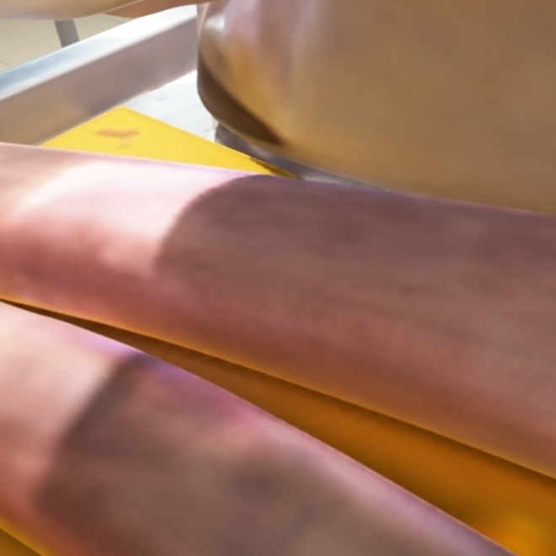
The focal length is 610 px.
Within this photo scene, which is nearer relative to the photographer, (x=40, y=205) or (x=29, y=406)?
(x=29, y=406)

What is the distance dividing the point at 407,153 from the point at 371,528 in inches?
4.54

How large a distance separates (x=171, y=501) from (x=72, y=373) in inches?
1.42

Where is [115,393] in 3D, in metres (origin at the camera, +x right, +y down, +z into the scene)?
(-0.031, 0.022, 0.119)

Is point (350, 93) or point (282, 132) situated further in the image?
point (282, 132)

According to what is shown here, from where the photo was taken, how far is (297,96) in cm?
19.5

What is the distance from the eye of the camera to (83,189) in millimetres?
159

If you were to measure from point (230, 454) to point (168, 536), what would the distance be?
0.016 meters

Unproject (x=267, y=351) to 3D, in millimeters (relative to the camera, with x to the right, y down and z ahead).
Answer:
(-2, 16, 133)

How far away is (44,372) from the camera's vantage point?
124mm

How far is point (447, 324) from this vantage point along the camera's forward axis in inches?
4.48

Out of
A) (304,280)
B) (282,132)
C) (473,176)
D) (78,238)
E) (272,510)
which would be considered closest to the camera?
(272,510)

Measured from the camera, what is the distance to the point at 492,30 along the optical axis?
14.8 centimetres

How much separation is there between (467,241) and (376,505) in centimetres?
5.8

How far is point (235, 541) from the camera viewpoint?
9.7 cm

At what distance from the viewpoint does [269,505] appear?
0.329 ft

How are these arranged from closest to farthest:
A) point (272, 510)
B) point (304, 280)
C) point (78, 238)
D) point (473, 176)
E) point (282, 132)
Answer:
point (272, 510) < point (304, 280) < point (78, 238) < point (473, 176) < point (282, 132)

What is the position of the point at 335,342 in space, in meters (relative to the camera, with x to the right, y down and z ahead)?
(0.011, 0.013, 0.121)

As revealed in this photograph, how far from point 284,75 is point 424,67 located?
0.167 ft

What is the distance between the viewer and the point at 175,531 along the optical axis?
9.9cm

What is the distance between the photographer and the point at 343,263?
5.01 inches
